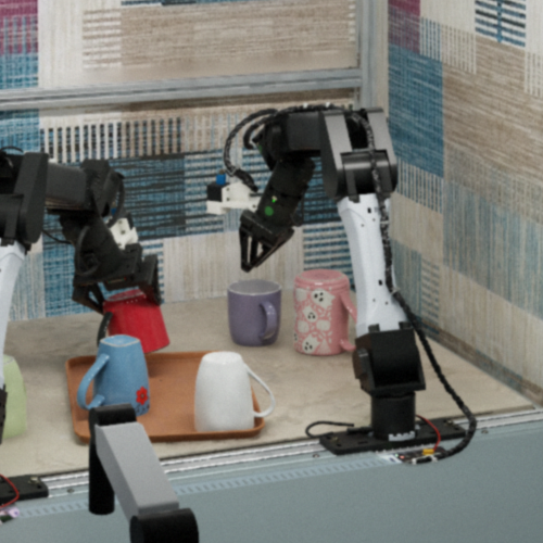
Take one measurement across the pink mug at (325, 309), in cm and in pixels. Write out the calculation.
Actual size ≈ 13.8 cm
Endpoints: (325, 269), (325, 356)
Apparent size = 356 - 269 = 87 px
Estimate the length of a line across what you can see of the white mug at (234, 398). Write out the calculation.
Actual size ≈ 10.9 cm
Endpoints: (234, 352), (234, 430)
Apparent size = 430 - 352 = 78 px
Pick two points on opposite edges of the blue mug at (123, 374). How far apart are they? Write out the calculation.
Actual size ≈ 9.1 cm
Endpoints: (88, 371), (148, 377)
Apparent size = √((148 - 88)² + (377 - 371)²) = 60 px
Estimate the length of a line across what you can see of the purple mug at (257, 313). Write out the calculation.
Actual size ≈ 8.5 cm
Endpoints: (227, 313), (281, 313)
Apparent size = 281 - 227 = 54 px
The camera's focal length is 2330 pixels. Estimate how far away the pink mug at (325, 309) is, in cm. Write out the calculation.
Depth = focal length · actual size / apparent size = 2330 · 13.8 / 87 = 369.6 cm
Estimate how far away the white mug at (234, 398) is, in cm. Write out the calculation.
Depth = focal length · actual size / apparent size = 2330 · 10.9 / 78 = 325.6 cm
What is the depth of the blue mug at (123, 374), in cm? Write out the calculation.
Depth = focal length · actual size / apparent size = 2330 · 9.1 / 60 = 353.4 cm
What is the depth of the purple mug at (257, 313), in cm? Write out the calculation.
Depth = focal length · actual size / apparent size = 2330 · 8.5 / 54 = 366.8 cm
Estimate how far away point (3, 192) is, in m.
3.128
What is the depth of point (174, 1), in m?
3.811
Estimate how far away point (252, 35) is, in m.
3.878
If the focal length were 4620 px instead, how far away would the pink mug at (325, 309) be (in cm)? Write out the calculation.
Depth = focal length · actual size / apparent size = 4620 · 13.8 / 87 = 732.8 cm
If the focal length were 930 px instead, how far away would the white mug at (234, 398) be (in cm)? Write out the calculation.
Depth = focal length · actual size / apparent size = 930 · 10.9 / 78 = 130.0 cm
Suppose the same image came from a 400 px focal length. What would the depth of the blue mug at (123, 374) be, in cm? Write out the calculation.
Depth = focal length · actual size / apparent size = 400 · 9.1 / 60 = 60.7 cm
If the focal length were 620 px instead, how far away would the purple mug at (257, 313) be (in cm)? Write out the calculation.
Depth = focal length · actual size / apparent size = 620 · 8.5 / 54 = 97.6 cm
